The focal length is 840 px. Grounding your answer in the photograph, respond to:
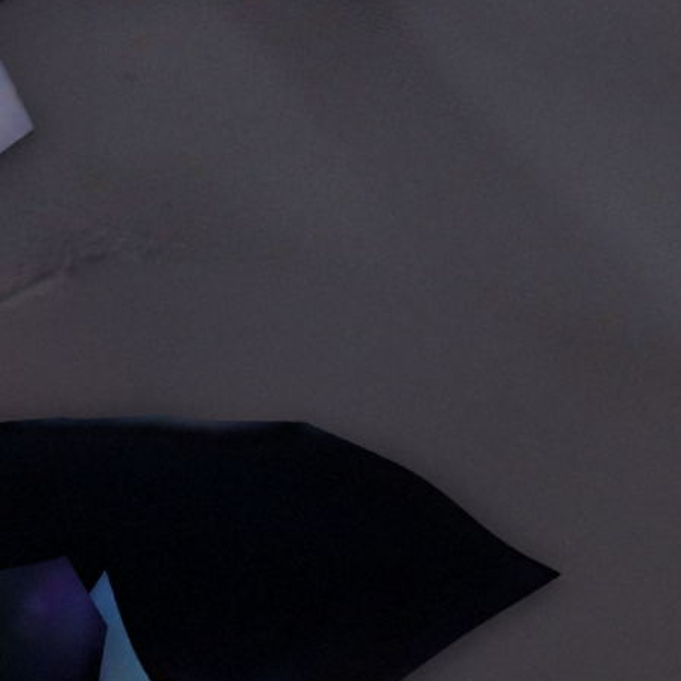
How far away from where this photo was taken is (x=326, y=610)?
25.0 cm

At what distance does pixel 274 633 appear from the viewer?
247mm

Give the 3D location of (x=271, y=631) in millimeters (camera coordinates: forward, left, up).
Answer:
(247, 17, -81)

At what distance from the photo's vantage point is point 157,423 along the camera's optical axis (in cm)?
28.8

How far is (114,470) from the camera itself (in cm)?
27.7

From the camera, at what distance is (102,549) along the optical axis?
263mm

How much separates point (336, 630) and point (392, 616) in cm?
1.6

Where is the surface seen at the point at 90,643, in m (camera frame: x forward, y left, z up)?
(0.228, 0.061, -0.076)

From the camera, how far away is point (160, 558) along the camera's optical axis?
260 mm

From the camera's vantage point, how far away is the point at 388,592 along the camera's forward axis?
0.826 ft

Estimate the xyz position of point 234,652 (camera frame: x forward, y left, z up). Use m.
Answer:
(0.244, 0.027, -0.085)

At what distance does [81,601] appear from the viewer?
233 mm

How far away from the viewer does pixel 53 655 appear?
228 mm
